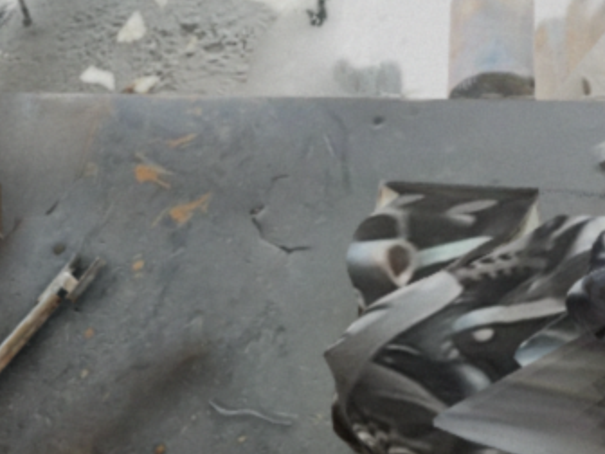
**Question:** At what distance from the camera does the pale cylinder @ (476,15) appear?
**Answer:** 46.0 inches.

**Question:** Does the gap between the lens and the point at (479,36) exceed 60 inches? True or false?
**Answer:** False.

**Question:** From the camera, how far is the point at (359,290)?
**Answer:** 21.1 inches.

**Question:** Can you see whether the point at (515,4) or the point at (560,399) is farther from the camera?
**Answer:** The point at (515,4).

